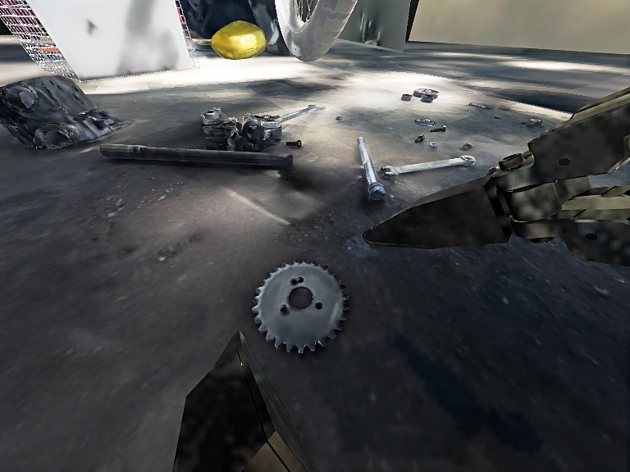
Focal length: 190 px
[INFO] distance from camera to the white wire cage at (128, 47): 0.640 m
[INFO] the motorcycle at (330, 25) distance to camera: 0.380 m
[INFO] proximity winner the shiny yellow bulb at (241, 37) vs the long dark bar at (176, 155): the long dark bar
[INFO] greater camera distance (the silver combination spanner at (465, 160), the grey sprocket at (276, 324)): the silver combination spanner
[INFO] point (549, 226) vs point (254, 134) closest: point (549, 226)
[INFO] measured depth of point (459, 198): 0.066 m
[INFO] Euclidean the grey sprocket at (276, 324)–the motorcycle at (330, 25): 0.542 m
